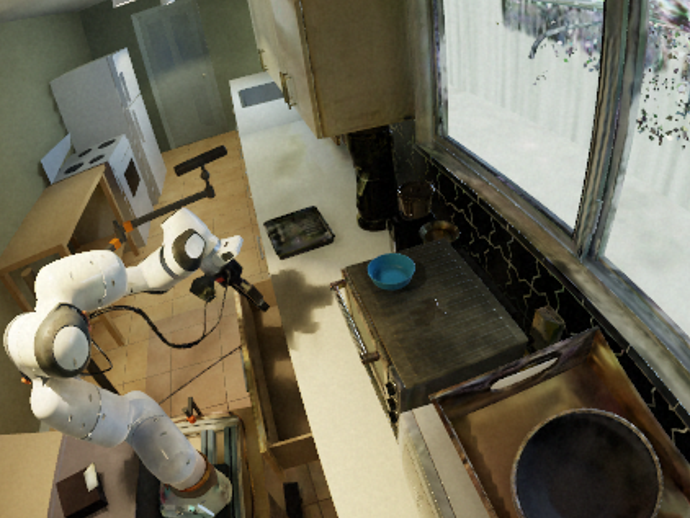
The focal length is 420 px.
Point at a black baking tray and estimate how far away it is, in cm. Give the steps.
Location: (293, 227)
Edges: (270, 241), (326, 223)
Size in pixels = sqrt((326 - 270)**2 + (241 - 223)**2) = 59 px
True size ~ 24.7 cm
Depth = focal length * true size / size in pixels = 420 * 24.7 / 59 = 175.8 cm
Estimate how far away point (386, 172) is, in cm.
151.2
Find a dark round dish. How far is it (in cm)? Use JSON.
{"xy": [573, 477], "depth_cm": 53.5}
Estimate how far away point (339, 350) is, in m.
1.22
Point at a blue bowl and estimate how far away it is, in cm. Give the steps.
Location: (385, 272)
Edges: (367, 272), (413, 272)
Size in pixels = 413 - 367 = 46 px
True size ~ 11.5 cm
Depth = focal length * true size / size in pixels = 420 * 11.5 / 46 = 105.0 cm
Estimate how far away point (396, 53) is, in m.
1.24
